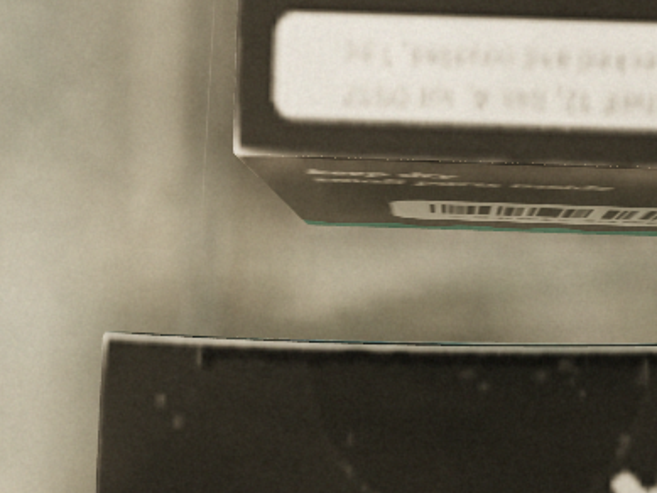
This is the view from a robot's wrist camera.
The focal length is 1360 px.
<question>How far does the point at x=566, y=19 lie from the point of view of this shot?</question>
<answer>10.4cm</answer>
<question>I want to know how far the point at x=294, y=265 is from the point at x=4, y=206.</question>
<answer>4.0cm</answer>
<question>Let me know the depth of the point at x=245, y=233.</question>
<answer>16.1cm</answer>
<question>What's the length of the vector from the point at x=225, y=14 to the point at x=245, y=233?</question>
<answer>2.6cm</answer>
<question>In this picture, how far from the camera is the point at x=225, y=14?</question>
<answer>16.4cm</answer>
